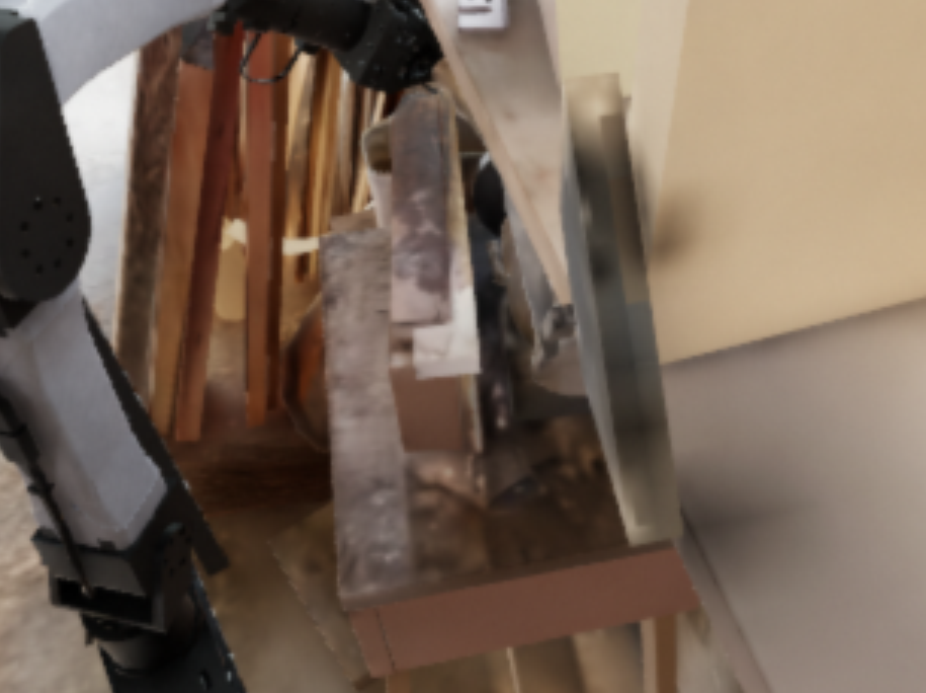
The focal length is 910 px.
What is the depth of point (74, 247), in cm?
43.9
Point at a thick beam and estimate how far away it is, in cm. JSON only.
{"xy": [144, 165], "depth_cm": 138.4}
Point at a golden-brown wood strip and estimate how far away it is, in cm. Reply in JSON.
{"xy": [323, 141], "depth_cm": 198.0}
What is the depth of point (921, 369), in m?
0.370
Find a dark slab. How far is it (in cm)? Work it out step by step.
Pixel: (623, 405)
Endpoints: (564, 79), (629, 543)
Span in the image = √((629 - 564)² + (543 - 79)²) = 469 px
True span ≈ 16.6 cm
Distance = focal length × true span / span in the image = 910 × 16.6 / 469 = 32.2 cm
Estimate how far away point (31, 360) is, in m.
0.451
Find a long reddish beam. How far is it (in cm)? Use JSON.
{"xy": [259, 281], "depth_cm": 169.4}
